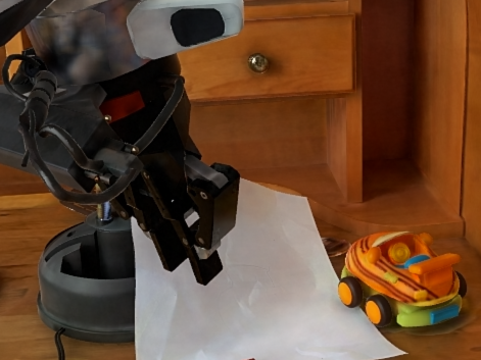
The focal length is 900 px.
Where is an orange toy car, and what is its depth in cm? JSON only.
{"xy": [438, 292], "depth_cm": 77.3}
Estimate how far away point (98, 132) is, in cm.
47.4
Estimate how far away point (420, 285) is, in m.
0.772
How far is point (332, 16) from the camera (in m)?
0.940
